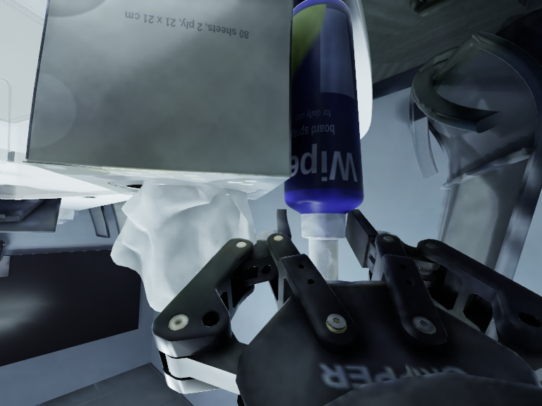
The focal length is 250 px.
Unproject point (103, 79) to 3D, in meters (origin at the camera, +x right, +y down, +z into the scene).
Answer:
(-0.071, -0.053, 0.105)

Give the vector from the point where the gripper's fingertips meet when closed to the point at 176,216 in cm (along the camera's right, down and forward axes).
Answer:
(-9.9, -0.2, 0.3)

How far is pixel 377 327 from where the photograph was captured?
0.079m

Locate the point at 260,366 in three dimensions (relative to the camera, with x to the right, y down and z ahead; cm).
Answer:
(-0.3, 4.4, 6.7)

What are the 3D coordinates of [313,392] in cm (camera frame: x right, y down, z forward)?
(1.1, 4.7, 6.1)

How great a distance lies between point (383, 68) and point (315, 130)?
4.993ft

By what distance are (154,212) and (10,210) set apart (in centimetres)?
126.9

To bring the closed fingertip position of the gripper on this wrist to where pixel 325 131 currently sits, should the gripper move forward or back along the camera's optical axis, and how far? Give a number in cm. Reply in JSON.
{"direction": "back", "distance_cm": 2.9}

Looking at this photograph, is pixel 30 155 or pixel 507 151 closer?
pixel 30 155

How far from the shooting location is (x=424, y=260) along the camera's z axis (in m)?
0.118

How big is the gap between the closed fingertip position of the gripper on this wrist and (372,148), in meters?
1.474

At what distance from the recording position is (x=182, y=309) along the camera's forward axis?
0.271 feet

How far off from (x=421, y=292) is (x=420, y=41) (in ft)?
4.875

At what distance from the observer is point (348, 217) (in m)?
0.166

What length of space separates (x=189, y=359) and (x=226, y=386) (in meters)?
0.014

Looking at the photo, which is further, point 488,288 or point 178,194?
point 178,194

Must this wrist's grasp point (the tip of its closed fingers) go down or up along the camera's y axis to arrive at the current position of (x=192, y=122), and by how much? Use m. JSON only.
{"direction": "up", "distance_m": 0.048}

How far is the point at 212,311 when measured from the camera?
0.082 m

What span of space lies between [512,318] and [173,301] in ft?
0.368

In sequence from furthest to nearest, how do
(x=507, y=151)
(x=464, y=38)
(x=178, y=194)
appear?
(x=464, y=38), (x=507, y=151), (x=178, y=194)

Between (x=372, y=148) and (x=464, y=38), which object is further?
(x=372, y=148)

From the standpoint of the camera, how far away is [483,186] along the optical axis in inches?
21.76

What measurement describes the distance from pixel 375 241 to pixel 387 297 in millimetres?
41

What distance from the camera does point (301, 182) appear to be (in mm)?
145

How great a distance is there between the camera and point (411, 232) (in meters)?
1.306

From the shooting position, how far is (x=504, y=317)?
82 millimetres

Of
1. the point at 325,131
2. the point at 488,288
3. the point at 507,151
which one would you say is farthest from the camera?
the point at 507,151
